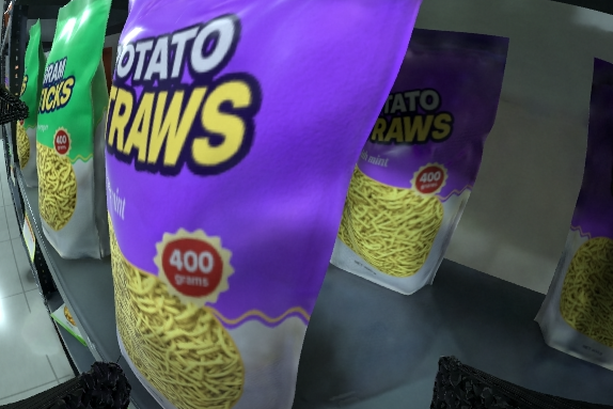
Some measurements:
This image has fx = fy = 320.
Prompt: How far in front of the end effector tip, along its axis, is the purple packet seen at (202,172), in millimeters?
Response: About 32 millimeters.

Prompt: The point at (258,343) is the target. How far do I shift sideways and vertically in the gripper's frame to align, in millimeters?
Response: Shift 8 millimeters left and 16 millimeters down.

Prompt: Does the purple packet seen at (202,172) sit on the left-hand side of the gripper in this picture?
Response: yes

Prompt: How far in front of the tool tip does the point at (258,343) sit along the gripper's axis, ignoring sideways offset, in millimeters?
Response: Roughly 40 millimeters ahead of the tips.

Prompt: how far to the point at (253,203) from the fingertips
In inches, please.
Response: Looks like 2.3 inches.

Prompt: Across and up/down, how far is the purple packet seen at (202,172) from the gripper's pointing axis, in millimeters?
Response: Go 23 millimeters left and 56 millimeters up.

